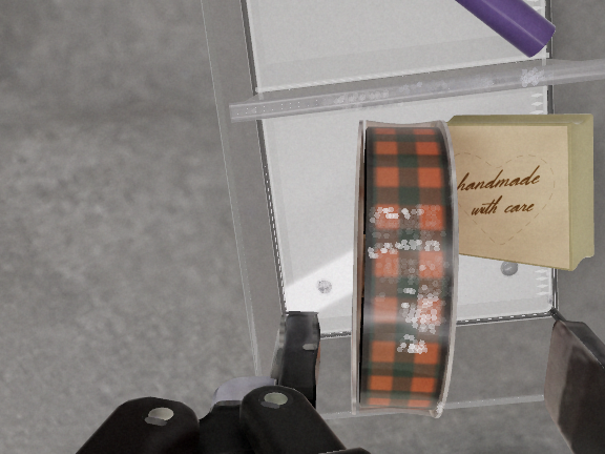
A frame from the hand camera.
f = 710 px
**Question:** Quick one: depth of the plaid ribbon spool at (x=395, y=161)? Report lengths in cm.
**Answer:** 20.5 centimeters

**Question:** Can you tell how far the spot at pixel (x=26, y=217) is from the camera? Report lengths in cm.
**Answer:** 29.5 centimeters

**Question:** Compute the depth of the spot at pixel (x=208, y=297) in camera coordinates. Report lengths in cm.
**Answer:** 30.3 centimeters

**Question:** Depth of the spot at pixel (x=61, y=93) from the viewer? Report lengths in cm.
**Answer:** 27.2 centimeters

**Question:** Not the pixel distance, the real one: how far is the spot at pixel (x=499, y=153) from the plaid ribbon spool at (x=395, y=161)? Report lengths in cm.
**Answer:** 5.9 centimeters

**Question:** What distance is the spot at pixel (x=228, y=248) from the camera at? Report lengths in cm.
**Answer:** 29.7 centimeters

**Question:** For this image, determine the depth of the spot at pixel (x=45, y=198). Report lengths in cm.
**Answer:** 29.2 centimeters

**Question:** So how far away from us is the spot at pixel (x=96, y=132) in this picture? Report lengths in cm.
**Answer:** 28.4 centimeters

